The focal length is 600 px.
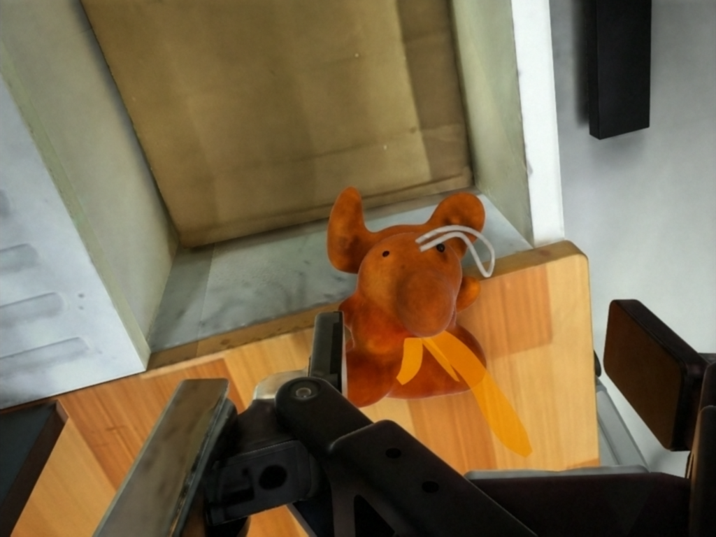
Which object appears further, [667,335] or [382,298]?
[382,298]

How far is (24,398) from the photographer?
0.703ft

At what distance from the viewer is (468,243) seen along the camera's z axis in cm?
20.1

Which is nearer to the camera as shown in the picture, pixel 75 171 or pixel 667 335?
pixel 667 335

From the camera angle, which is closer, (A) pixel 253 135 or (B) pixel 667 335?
(B) pixel 667 335

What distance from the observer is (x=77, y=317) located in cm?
20.3

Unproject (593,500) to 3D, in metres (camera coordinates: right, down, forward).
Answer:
(0.035, 0.035, 0.090)

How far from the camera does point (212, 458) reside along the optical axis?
0.335ft

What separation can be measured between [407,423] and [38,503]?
148 millimetres

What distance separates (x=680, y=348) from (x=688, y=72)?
80.5 centimetres

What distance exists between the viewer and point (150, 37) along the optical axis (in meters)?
0.260

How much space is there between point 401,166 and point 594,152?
0.631m

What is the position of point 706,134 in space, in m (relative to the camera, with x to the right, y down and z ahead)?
(0.484, -0.186, 0.840)

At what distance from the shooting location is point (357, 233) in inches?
8.31

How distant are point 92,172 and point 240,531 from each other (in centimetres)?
16.0

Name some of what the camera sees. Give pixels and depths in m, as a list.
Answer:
- orange stuffed toy [397,333]: 0.191 m

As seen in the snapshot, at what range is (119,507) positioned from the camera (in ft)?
0.277

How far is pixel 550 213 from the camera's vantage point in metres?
0.225
